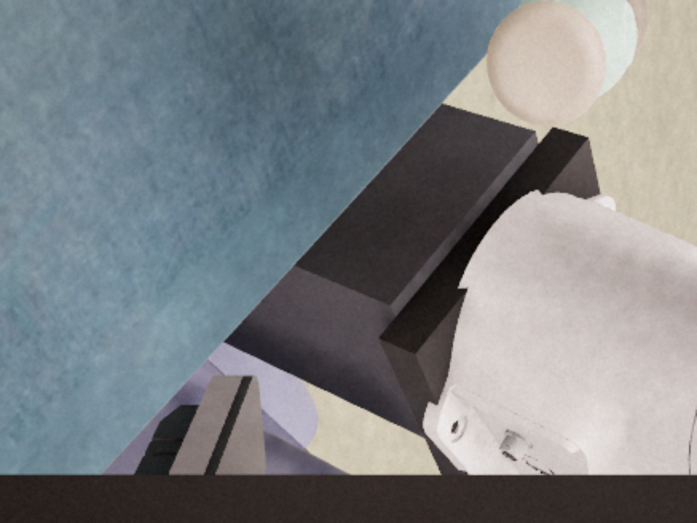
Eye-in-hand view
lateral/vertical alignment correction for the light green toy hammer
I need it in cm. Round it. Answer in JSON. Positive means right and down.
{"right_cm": 1, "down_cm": -3}
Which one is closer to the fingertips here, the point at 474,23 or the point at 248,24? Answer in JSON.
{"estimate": "point at 248,24"}
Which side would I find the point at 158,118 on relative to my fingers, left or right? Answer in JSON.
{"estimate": "left"}
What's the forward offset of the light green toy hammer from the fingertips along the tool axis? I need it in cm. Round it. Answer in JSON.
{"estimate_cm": 14}
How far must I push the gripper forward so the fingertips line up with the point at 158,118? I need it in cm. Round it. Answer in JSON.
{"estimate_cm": 26}
